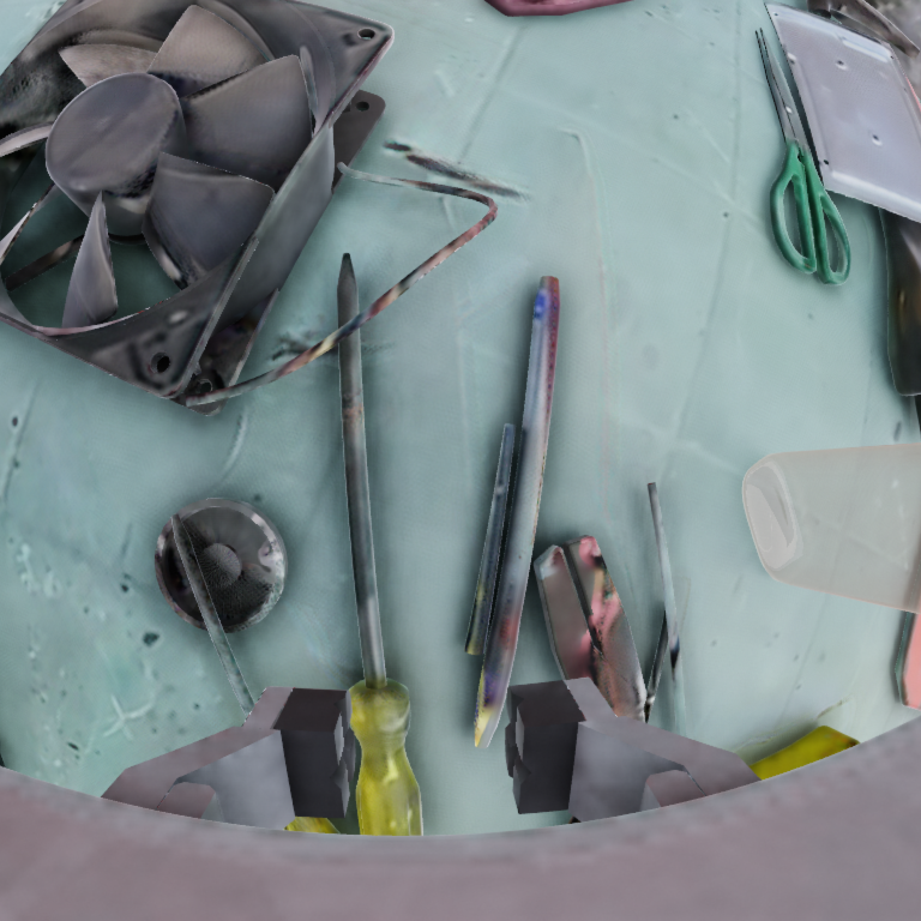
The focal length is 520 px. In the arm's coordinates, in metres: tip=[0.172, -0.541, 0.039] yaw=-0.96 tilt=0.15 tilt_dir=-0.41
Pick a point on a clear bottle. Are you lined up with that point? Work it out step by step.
Clear bottle: at (806, 511)
Spot straight below the gripper: (402, 630)
Error right in the picture ~ 0.117 m
Error up in the picture ~ 0.030 m
Picture right, in the arm's axes = (cos(yaw), sin(yaw)) = (cos(-0.96), sin(-0.96)) = (0.574, -0.819)
Picture up, in the arm's axes = (-sin(yaw), cos(yaw)) = (0.819, 0.574)
Move = error right * picture right + error up * picture up = 0.117 * (0.574, -0.819) + 0.030 * (0.819, 0.574) = (0.092, -0.079) m
New position = tip + move = (0.172, -0.541) + (0.092, -0.079) = (0.264, -0.620) m
Distance to move = sqrt(0.092**2 + (-0.079)**2) = 0.121 m
Lined up (within 0.02 m)? 0.121 >= 0.02, so no
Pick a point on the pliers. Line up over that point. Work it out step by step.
Pliers: at (575, 657)
Spot straight below the gripper: (402, 630)
Error right in the picture ~ 0.049 m
Error up in the picture ~ -0.010 m
Picture right, in the arm's axes = (cos(yaw), sin(yaw)) = (cos(-0.96), sin(-0.96)) = (0.574, -0.819)
Picture up, in the arm's axes = (-sin(yaw), cos(yaw)) = (0.819, 0.574)
Move = error right * picture right + error up * picture up = 0.049 * (0.574, -0.819) + (-0.010) * (0.819, 0.574) = (0.020, -0.046) m
New position = tip + move = (0.172, -0.541) + (0.020, -0.046) = (0.192, -0.587) m
Distance to move = sqrt(0.020**2 + (-0.046)**2) = 0.050 m
Lined up before moving (within 0.02 m)? 0.050 >= 0.02, so no
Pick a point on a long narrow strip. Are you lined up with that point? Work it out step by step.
Long narrow strip: at (491, 693)
Spot straight below the gripper: (402, 630)
Error right in the picture ~ 0.024 m
Error up in the picture ~ -0.018 m
Picture right, in the arm's axes = (cos(yaw), sin(yaw)) = (cos(-0.96), sin(-0.96)) = (0.574, -0.819)
Picture up, in the arm's axes = (-sin(yaw), cos(yaw)) = (0.819, 0.574)
Move = error right * picture right + error up * picture up = 0.024 * (0.574, -0.819) + (-0.018) * (0.819, 0.574) = (-0.001, -0.030) m
New position = tip + move = (0.172, -0.541) + (-0.001, -0.030) = (0.171, -0.571) m
Distance to move = sqrt((-0.001)**2 + (-0.030)**2) = 0.030 m
Lined up (within 0.02 m)? 0.030 >= 0.02, so no
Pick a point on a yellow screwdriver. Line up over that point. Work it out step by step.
Yellow screwdriver: at (402, 812)
Spot straight below the gripper: (402, 630)
Error right in the picture ~ -0.003 m
Error up in the picture ~ -0.050 m
Picture right, in the arm's axes = (cos(yaw), sin(yaw)) = (cos(-0.96), sin(-0.96)) = (0.574, -0.819)
Picture up, in the arm's axes = (-sin(yaw), cos(yaw)) = (0.819, 0.574)
Move = error right * picture right + error up * picture up = -0.003 * (0.574, -0.819) + (-0.050) * (0.819, 0.574) = (-0.043, -0.026) m
New position = tip + move = (0.172, -0.541) + (-0.043, -0.026) = (0.129, -0.567) m
Distance to move = sqrt((-0.043)**2 + (-0.026)**2) = 0.050 m
Lined up before moving (within 0.02 m)? 0.050 >= 0.02, so no
